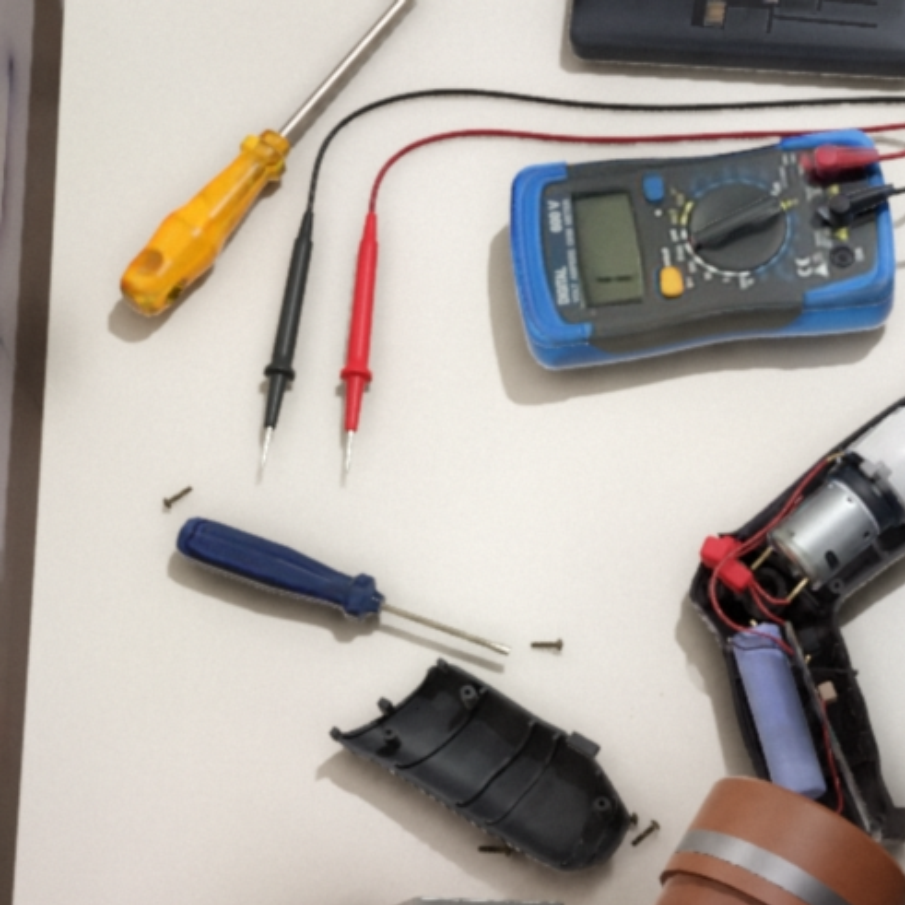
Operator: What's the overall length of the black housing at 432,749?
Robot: It measures roughly 0.10 meters.
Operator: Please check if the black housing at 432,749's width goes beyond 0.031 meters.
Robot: Yes
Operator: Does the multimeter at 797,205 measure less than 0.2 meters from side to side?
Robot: Yes
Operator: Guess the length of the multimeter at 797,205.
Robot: 0.15 meters.
